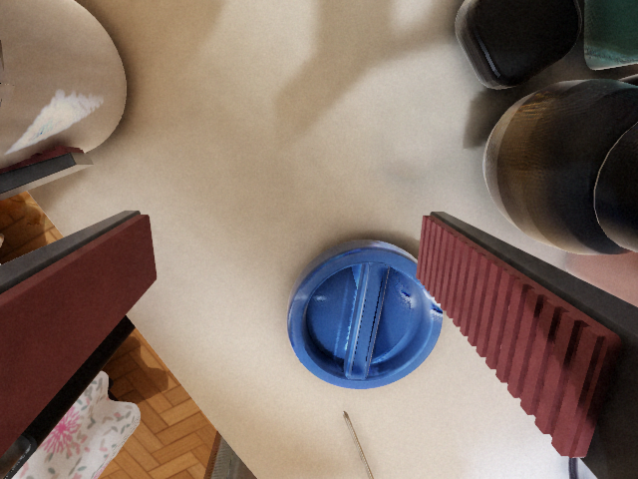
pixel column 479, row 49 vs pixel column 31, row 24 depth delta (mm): 55
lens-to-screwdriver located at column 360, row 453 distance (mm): 231
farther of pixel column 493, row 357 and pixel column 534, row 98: pixel column 534, row 98
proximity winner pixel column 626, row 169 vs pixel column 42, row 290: pixel column 42, row 290
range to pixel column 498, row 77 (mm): 161
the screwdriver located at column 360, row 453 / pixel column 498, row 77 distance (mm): 229
